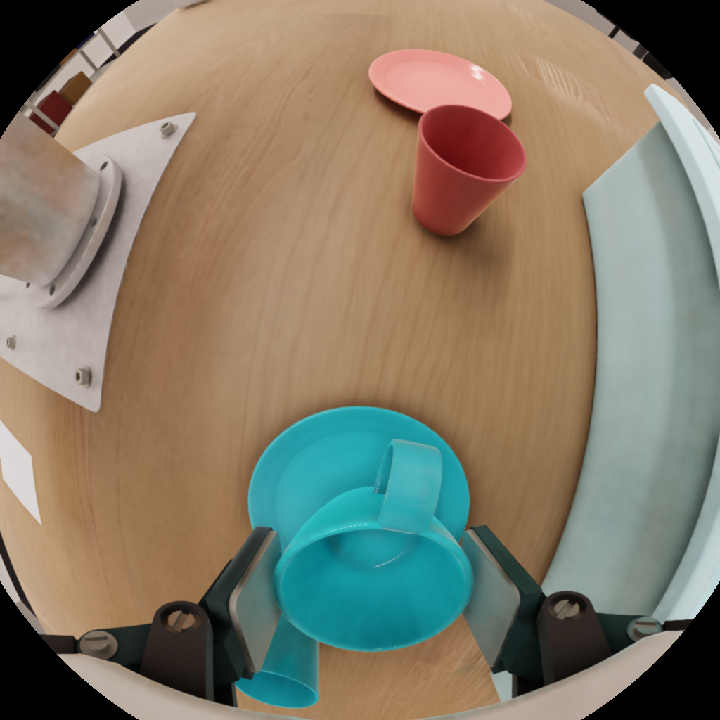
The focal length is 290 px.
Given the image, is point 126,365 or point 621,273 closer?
point 621,273

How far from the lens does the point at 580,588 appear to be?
0.086 m

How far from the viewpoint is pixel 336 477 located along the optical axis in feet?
0.398

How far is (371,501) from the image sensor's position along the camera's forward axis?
77 mm

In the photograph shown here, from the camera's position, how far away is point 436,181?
8.8 cm

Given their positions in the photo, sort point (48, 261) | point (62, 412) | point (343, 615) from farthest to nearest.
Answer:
point (62, 412)
point (48, 261)
point (343, 615)

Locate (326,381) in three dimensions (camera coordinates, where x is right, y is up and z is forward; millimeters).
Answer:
(-15, -9, 126)

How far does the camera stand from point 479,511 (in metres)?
0.123

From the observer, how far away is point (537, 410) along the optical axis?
0.412 ft

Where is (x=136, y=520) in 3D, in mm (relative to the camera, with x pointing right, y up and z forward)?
(-138, -99, 122)

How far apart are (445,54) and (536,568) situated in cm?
36.1

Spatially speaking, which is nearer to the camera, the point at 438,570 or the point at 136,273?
the point at 438,570

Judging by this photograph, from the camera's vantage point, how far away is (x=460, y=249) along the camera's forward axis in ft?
0.424

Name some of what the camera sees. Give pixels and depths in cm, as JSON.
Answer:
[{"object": "teal teacup", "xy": [415, 576], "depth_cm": 9.0}, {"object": "red cup", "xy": [451, 195], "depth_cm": 9.1}]

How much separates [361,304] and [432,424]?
0.063 m

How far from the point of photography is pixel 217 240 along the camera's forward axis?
0.130 m

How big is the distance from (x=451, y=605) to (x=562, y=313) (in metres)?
0.143

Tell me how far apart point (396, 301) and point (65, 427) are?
9.21 inches
